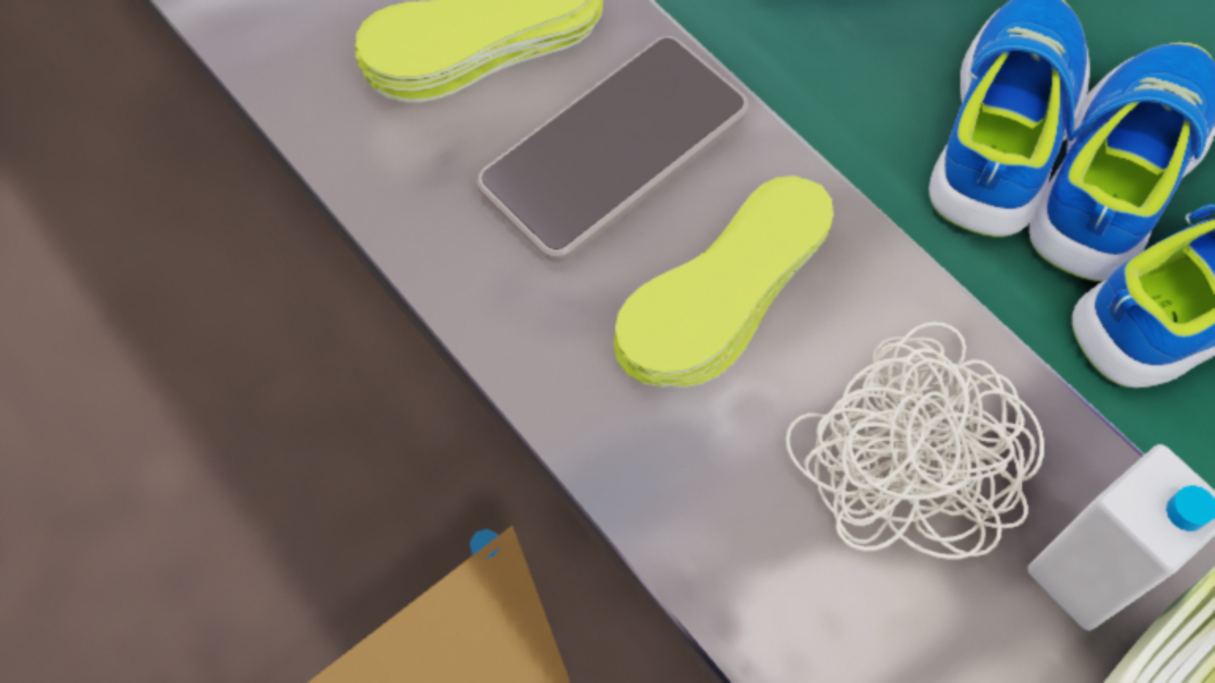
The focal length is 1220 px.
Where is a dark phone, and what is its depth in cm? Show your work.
Position in the image: (557, 196)
Endpoints: (511, 225), (711, 67)
Apparent span = sqrt((711 - 511)^2 + (225 - 67)^2) = 255 px
Real span ≈ 16.0 cm
Distance from the camera = focal length * real span / apparent span = 1220 * 16.0 / 255 = 76.5 cm
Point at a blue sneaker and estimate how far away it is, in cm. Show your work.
Position in the image: (1173, 329)
Endpoints: (1132, 257), (1210, 357)
Apparent span = sqrt((1210 - 1132)^2 + (357 - 257)^2) = 127 px
Real span ≈ 7.2 cm
Distance from the camera = focal length * real span / apparent span = 1220 * 7.2 / 127 = 69.2 cm
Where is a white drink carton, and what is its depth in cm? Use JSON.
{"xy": [1101, 581], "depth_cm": 55.3}
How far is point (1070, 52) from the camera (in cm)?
73.0
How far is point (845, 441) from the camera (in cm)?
61.4
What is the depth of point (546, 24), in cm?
74.6
